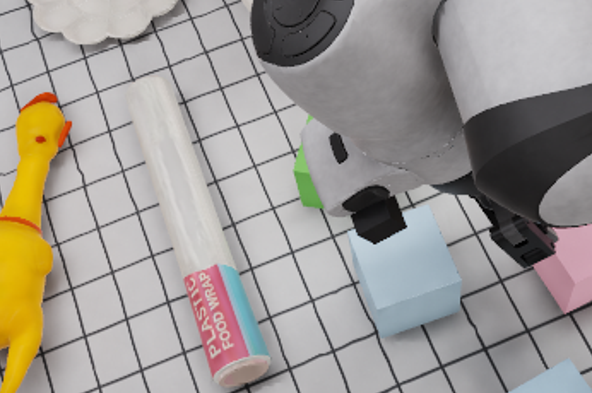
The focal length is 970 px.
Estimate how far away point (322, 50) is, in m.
0.454
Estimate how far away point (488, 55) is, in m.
0.443
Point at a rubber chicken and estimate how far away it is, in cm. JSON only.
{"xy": [2, 282], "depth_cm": 80.4}
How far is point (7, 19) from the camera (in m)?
1.022
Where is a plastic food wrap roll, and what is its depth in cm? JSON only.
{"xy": [224, 335], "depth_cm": 77.4}
